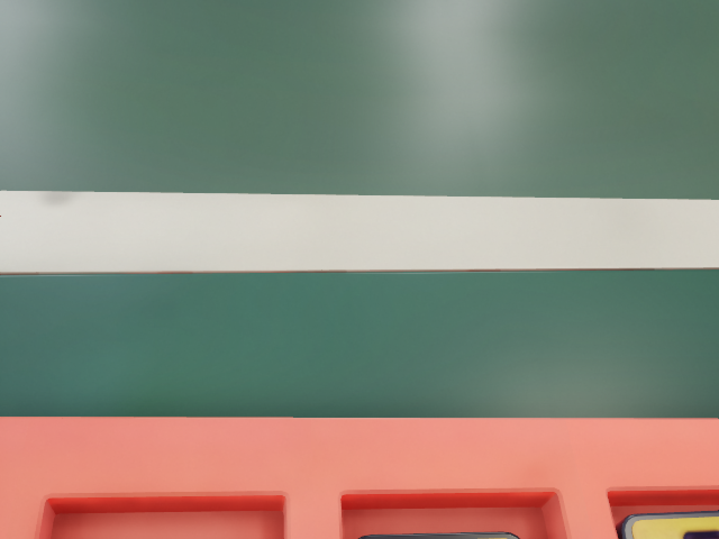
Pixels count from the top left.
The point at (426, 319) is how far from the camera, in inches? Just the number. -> 10.8
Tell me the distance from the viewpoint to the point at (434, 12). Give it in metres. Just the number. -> 0.386
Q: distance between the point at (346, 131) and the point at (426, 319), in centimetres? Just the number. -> 9.8
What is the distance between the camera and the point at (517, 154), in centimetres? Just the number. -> 33.5
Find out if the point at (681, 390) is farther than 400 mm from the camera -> No.
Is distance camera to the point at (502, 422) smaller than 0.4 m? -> Yes.
